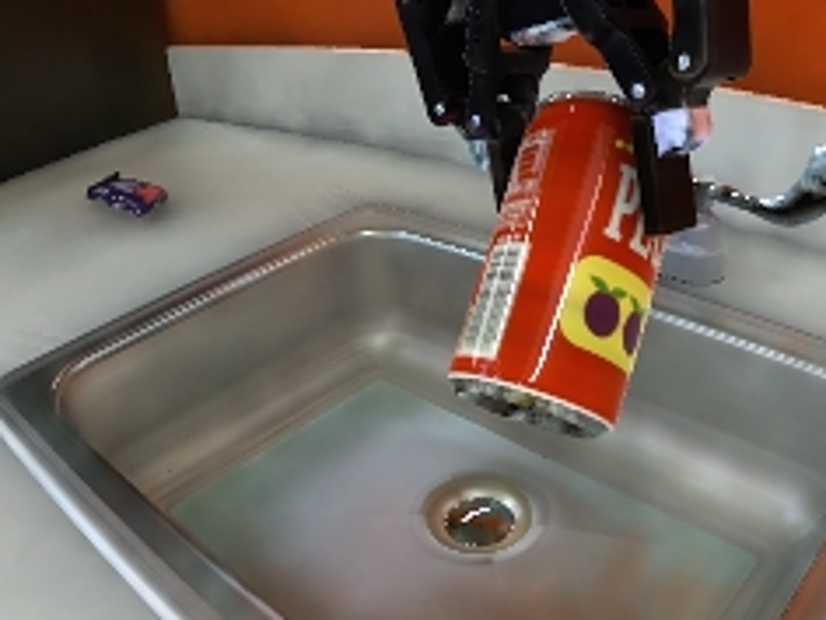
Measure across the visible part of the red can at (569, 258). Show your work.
True size ≈ 5.3 cm
Endpoints: (494, 235), (653, 285)
Size in pixels = √((653 − 494)² + (285 − 235)²) = 167 px
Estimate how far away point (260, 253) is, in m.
0.595
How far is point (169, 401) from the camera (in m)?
0.548
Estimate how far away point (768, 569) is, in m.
0.399
